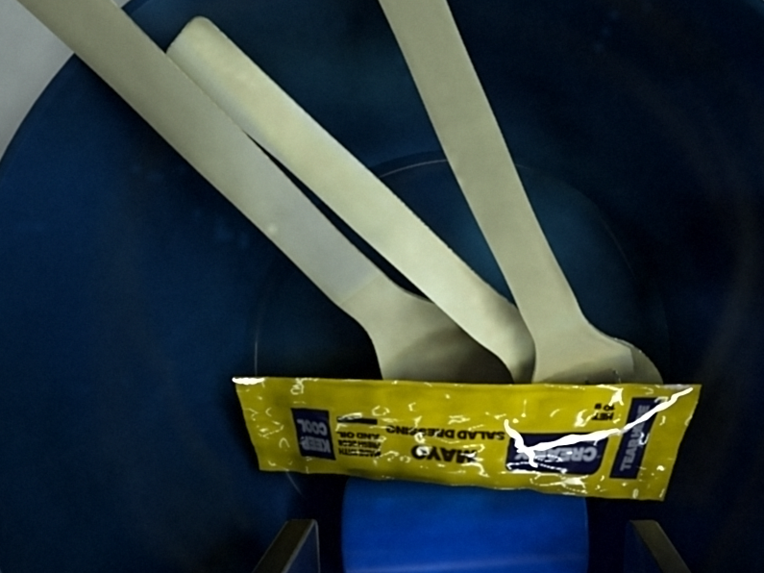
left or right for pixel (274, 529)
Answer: Left
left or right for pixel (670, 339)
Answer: Right
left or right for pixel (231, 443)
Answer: Left
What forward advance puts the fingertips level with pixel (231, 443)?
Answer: ~15 mm
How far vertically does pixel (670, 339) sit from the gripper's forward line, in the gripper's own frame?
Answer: 46 mm up
